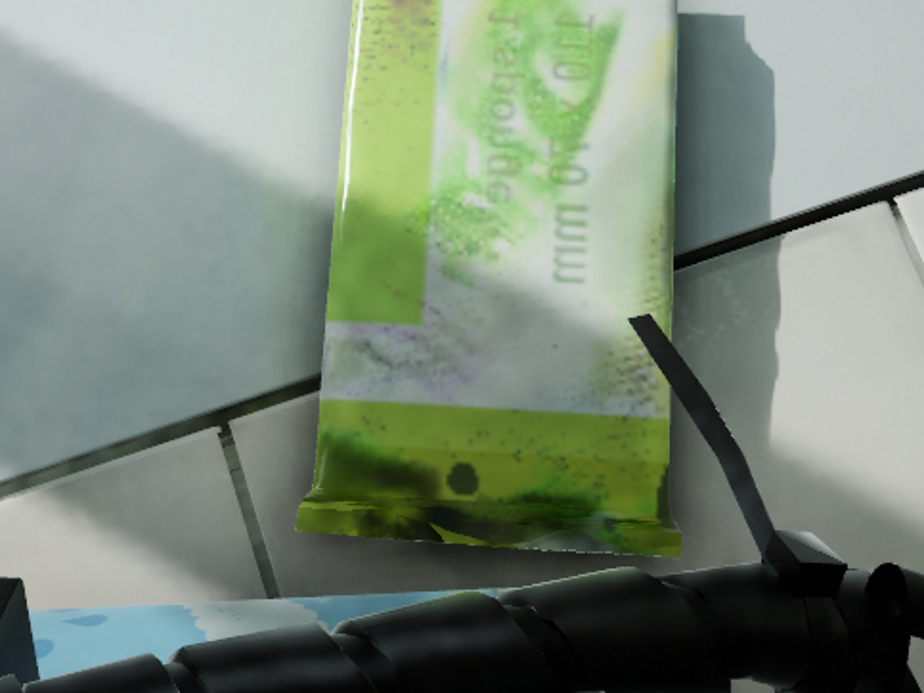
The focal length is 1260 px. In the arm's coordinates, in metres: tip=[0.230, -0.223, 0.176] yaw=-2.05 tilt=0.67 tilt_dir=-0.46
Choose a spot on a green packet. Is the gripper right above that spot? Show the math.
Green packet: at (534, 368)
Going straight down, the gripper lands at: (436, 590)
Offset right in the picture ≈ 0.019 m
Offset up in the picture ≈ 0.043 m
Picture right, in the arm's axes = (cos(yaw), sin(yaw)) = (cos(-2.05), sin(-2.05)) = (-0.461, -0.887)
Picture up, in the arm's axes = (-sin(yaw), cos(yaw)) = (0.887, -0.461)
Move = offset right × picture right + offset up × picture up = 0.019 × (-0.461, -0.887) + 0.043 × (0.887, -0.461) = (0.029, -0.037) m
Target = tip + move = (0.230, -0.223) + (0.029, -0.037) = (0.259, -0.260) m
Distance to move = √(0.029² + (-0.037)²) = 0.047 m
Lined up (within 0.02 m)? 0.047 ≥ 0.02, so no
